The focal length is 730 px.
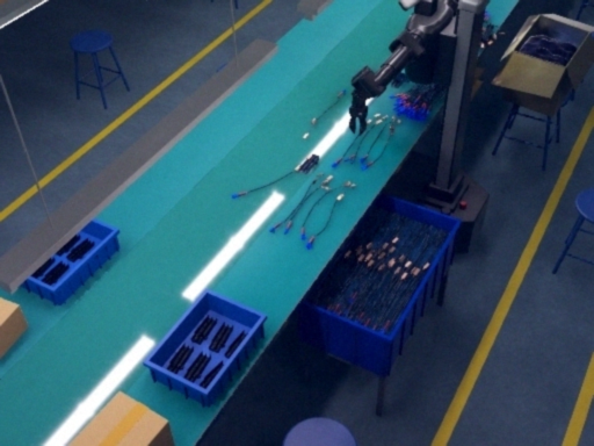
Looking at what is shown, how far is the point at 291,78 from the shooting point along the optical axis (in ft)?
13.82

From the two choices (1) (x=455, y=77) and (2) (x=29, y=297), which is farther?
(1) (x=455, y=77)

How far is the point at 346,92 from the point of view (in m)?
4.10

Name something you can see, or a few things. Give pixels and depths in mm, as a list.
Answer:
- blue stool (557,129): 4867 mm
- blue crate (317,330): 3283 mm

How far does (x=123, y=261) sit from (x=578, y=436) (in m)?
2.21

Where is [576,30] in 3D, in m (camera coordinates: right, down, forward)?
(1.703, -1.172, 4.477)

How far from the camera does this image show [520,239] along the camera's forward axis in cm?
429.7

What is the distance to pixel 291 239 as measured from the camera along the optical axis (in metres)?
3.26

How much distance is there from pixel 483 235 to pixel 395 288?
121.0cm

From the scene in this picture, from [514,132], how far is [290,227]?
2.40m

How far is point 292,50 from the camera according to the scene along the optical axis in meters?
4.43

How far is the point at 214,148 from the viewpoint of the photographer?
12.316 ft

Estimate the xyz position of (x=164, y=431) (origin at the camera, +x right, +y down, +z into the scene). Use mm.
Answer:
(-438, 686, 2418)

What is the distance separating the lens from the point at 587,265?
13.580ft

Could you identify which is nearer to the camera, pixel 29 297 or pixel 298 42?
pixel 29 297

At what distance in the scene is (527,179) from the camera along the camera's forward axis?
4688 mm

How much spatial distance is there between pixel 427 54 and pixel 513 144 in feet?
5.64

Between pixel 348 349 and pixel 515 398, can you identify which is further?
pixel 515 398
